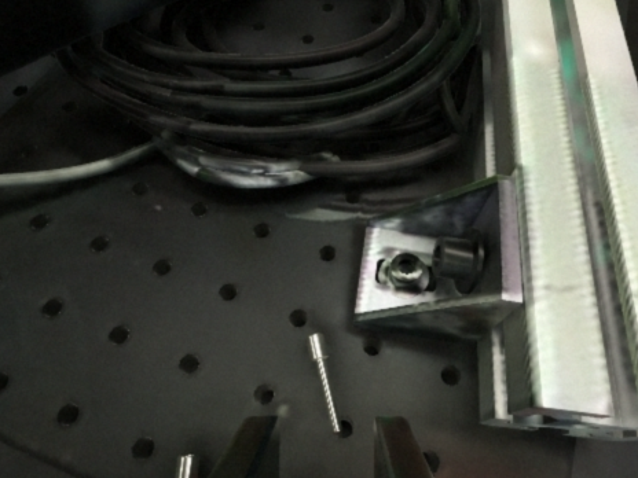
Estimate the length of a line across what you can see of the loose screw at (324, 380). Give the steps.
Real size ≈ 2.9 cm
Endpoints: (313, 333), (338, 432)
Apparent size = √((338 - 313)² + (432 - 333)²) = 102 px
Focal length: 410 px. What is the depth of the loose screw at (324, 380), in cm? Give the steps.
Distance = focal length × real size / apparent size = 410 × 2.9 / 102 = 11.7 cm
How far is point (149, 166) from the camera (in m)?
0.161
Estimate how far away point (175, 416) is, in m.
0.121
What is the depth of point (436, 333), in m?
0.124
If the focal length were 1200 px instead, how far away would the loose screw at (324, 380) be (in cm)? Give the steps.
Distance = focal length × real size / apparent size = 1200 × 2.9 / 102 = 34.1 cm
